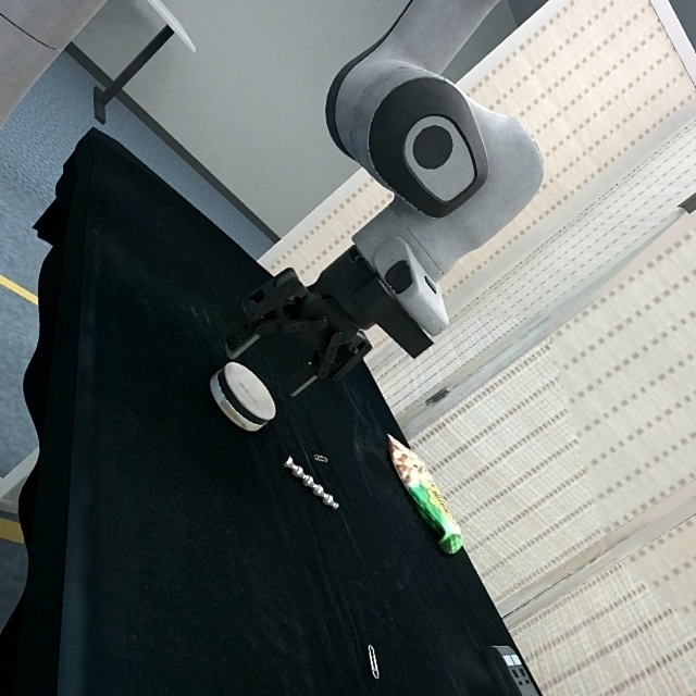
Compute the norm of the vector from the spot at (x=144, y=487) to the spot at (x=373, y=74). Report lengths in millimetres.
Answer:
approximately 373 millimeters
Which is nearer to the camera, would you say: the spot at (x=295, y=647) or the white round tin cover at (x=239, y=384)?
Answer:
the spot at (x=295, y=647)
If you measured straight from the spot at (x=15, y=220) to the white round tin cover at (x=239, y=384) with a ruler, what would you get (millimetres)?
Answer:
approximately 1667 millimeters
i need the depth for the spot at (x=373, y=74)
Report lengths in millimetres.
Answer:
approximately 441 millimeters
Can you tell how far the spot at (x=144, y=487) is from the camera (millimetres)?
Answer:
approximately 354 millimeters
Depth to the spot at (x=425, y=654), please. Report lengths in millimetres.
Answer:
approximately 526 millimeters
